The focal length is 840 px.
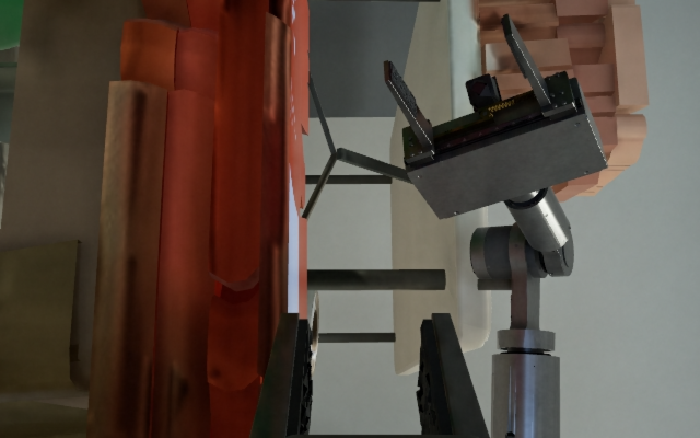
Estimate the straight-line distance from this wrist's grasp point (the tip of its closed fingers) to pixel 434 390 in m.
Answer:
0.032

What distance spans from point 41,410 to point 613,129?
2.673ft

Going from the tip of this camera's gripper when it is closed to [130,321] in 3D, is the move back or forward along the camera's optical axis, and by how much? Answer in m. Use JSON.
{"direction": "forward", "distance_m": 0.133}

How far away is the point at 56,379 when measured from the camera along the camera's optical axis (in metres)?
0.344

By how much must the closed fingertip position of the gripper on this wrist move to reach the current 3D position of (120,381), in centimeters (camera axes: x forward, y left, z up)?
(12.7, 9.0, -2.9)

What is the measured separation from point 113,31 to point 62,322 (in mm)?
138

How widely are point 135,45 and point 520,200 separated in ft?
1.675

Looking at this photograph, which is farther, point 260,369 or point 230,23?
point 230,23

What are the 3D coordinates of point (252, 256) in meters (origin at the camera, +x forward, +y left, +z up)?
(0.317, 0.037, -0.014)

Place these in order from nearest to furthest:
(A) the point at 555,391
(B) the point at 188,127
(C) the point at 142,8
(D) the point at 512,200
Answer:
1. (B) the point at 188,127
2. (C) the point at 142,8
3. (D) the point at 512,200
4. (A) the point at 555,391

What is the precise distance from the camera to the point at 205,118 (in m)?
0.355

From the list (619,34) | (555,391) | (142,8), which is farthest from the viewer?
(619,34)

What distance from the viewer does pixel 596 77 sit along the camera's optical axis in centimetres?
112.4

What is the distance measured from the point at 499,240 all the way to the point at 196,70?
1.940 ft

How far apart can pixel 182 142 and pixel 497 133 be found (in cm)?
43.3

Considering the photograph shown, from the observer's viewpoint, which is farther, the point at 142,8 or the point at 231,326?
the point at 142,8

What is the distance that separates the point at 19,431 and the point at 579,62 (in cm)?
90.2

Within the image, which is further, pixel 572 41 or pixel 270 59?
pixel 572 41

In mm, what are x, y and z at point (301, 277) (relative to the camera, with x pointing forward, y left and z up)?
(590, 34, -41)

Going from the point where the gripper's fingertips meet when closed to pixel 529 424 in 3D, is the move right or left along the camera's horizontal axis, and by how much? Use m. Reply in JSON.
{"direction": "right", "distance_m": 0.178}

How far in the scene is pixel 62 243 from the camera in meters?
0.355

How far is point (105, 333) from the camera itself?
31.6 centimetres

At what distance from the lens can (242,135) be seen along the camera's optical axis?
0.335 metres

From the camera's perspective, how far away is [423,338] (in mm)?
177

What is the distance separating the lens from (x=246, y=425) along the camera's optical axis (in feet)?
1.125

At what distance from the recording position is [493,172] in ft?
2.486

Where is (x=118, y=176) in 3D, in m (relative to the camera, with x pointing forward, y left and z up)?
(0.331, 0.092, 0.017)
